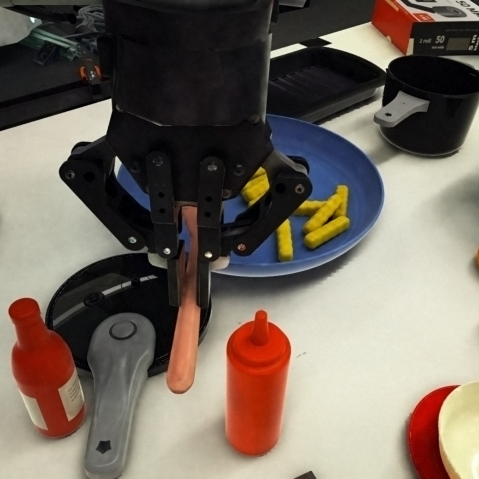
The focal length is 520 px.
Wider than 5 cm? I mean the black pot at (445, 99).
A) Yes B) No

A

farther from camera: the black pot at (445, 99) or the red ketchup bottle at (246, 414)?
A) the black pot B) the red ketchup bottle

A

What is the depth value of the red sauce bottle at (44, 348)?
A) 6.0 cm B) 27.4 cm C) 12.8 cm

B

